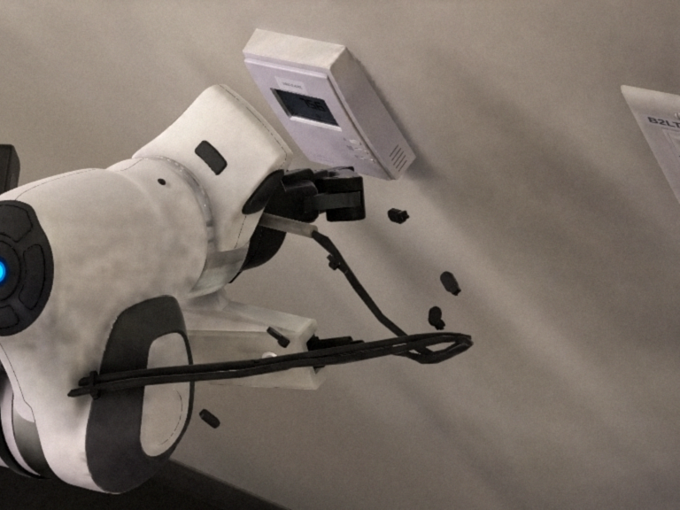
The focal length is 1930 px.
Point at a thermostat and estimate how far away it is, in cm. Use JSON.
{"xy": [325, 88], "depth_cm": 125.6}
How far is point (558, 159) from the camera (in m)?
1.203
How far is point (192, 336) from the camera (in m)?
1.159
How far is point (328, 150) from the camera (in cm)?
133.1
